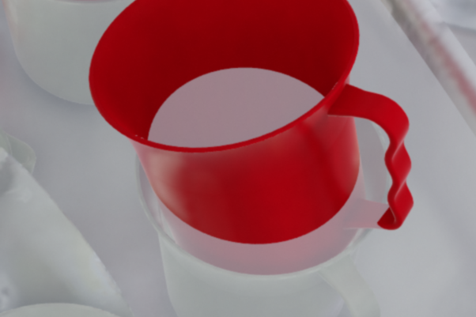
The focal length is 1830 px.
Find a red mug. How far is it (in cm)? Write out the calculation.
Position in the image: (228, 183)
Edge pixels: (104, 119), (365, 90)
Apparent size = sqrt((365 - 104)^2 + (119 - 90)^2) = 263 px
Physical size ≈ 8.3 cm
Depth = focal length * physical size / apparent size = 1830 * 8.3 / 263 = 57.8 cm
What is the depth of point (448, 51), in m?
0.64
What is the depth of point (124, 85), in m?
0.61
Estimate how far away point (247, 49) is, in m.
0.64
